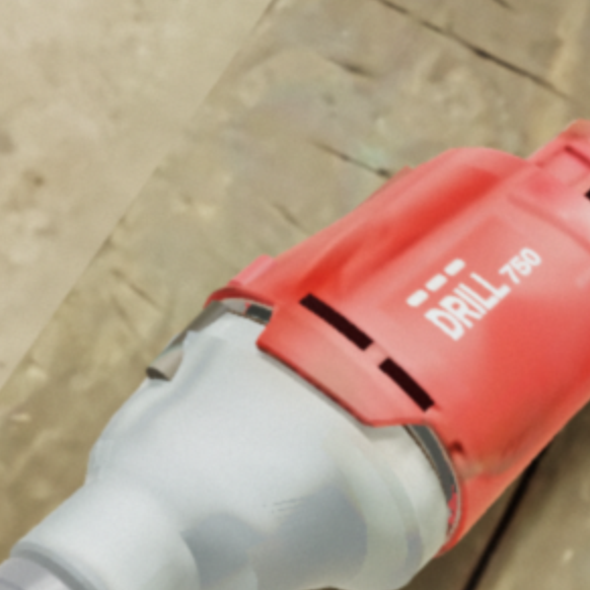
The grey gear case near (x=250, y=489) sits 54 centimeters from the camera.
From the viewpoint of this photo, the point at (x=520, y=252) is 59 centimeters away.
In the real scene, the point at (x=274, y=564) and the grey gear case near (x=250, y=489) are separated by 2 centimeters, point to point.
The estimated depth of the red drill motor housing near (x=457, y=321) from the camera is 57 centimeters.
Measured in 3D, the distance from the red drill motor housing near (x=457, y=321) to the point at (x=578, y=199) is 6 centimeters.
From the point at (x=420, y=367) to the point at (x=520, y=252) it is 5 centimeters.
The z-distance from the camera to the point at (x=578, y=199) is 61 centimeters.
